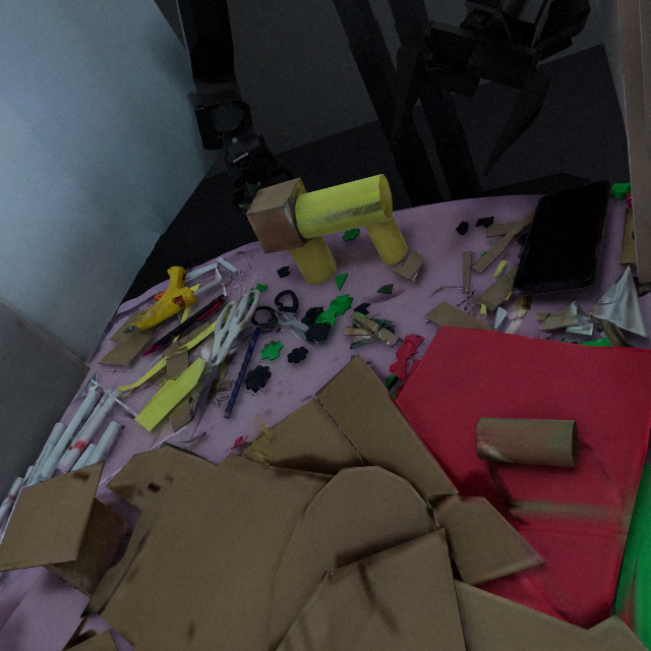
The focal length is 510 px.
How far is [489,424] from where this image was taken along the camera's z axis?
0.41 meters

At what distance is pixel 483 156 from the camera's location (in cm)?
213.0

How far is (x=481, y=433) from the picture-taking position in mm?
404

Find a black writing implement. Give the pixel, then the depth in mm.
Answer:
[172, 335], 775 mm

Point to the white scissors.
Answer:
(231,327)

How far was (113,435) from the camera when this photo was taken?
67.7 cm

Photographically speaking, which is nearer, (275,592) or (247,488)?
(275,592)

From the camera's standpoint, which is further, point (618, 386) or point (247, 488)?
point (247, 488)

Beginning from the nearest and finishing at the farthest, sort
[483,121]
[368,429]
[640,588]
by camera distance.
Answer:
[640,588] < [368,429] < [483,121]

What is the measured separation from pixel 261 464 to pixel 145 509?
13.9 cm

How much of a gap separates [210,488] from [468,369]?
0.29m

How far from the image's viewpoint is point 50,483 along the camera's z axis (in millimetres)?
561

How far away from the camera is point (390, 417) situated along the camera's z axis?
48.1 cm

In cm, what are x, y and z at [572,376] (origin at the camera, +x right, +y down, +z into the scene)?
(20.9, 4.4, 43.6)

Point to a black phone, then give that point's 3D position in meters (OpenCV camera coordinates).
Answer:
(563, 215), at (0.260, -0.121, 0.564)

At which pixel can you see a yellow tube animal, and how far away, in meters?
(272,214), 0.638 meters

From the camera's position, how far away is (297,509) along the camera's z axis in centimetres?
47.7

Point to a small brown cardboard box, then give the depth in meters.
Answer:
(89, 547), 0.522 meters

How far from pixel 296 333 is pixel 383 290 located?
0.408ft

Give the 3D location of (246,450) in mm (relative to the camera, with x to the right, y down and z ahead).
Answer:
(-86, 137, 565)

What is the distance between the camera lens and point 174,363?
720 mm

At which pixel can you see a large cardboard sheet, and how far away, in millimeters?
(206, 539), 501 millimeters

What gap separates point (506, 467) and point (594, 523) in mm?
74
